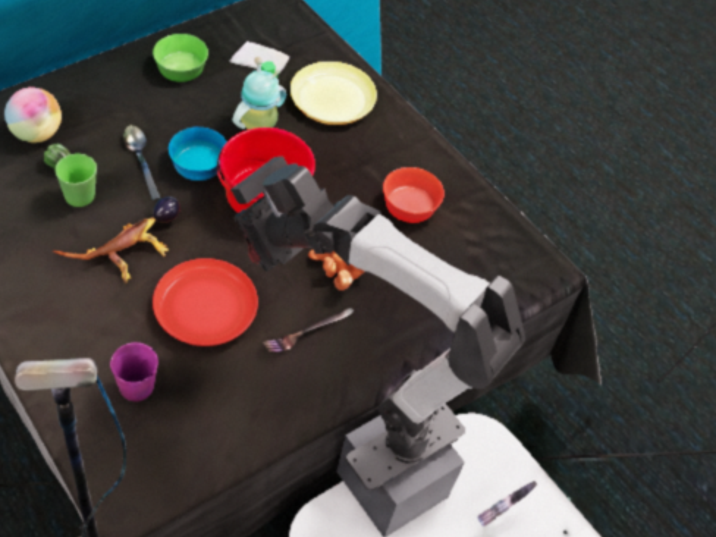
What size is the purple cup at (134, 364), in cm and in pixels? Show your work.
Actual size ~ 9.6 cm
Edges: (127, 343), (146, 398)
Apparent size = sqrt((146 - 127)**2 + (398 - 343)**2) = 58 px
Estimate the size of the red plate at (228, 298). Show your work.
Actual size ~ 18.6 cm
Edges: (152, 302), (257, 302)
Apparent size = 257 - 152 = 105 px
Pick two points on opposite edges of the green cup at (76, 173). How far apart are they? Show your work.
Actual size ~ 9.9 cm
Edges: (76, 154), (76, 206)
Apparent size = 206 - 154 = 52 px
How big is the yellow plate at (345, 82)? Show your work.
Actual size ~ 18.3 cm
Edges: (290, 93), (377, 93)
Apparent size = 377 - 290 = 87 px
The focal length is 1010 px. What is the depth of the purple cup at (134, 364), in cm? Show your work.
Distance from the camera = focal length * actual size / apparent size = 1010 * 9.6 / 58 = 167.2 cm
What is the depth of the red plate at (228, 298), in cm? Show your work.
Distance from the camera = focal length * actual size / apparent size = 1010 * 18.6 / 105 = 178.9 cm
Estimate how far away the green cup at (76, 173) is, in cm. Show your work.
Distance from the camera = focal length * actual size / apparent size = 1010 * 9.9 / 52 = 192.3 cm
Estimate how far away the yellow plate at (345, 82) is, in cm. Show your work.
Distance from the camera = focal length * actual size / apparent size = 1010 * 18.3 / 87 = 212.4 cm
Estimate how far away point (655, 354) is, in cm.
246.1
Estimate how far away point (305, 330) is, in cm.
176.5
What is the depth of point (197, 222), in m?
1.915
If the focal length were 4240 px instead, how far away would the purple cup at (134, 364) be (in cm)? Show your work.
Distance from the camera = focal length * actual size / apparent size = 4240 * 9.6 / 58 = 701.8 cm
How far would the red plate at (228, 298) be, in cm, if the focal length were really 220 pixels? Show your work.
Distance from the camera = focal length * actual size / apparent size = 220 * 18.6 / 105 = 39.0 cm
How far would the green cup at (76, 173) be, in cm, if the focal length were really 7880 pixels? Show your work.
Distance from the camera = focal length * actual size / apparent size = 7880 * 9.9 / 52 = 1500.2 cm
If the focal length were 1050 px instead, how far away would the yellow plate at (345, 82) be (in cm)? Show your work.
Distance from the camera = focal length * actual size / apparent size = 1050 * 18.3 / 87 = 220.9 cm
